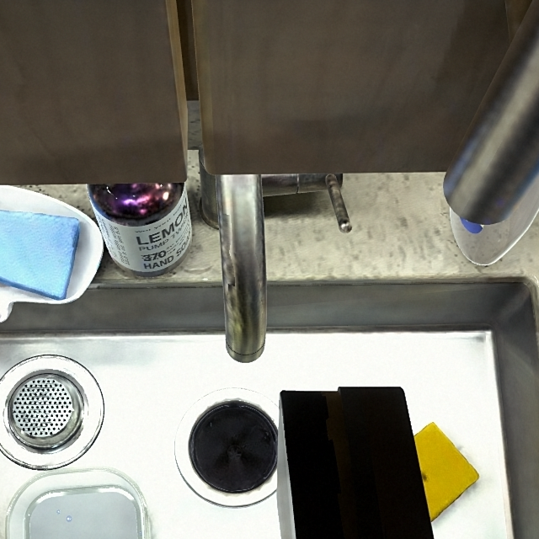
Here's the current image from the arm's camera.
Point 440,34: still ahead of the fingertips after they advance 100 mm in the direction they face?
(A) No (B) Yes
(A) No
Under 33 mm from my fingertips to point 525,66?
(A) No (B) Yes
(A) No
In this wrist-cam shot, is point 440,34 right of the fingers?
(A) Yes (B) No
(A) Yes
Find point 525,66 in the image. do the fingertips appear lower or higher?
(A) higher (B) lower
(B) lower
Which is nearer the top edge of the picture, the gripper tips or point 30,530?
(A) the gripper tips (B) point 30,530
(A) the gripper tips
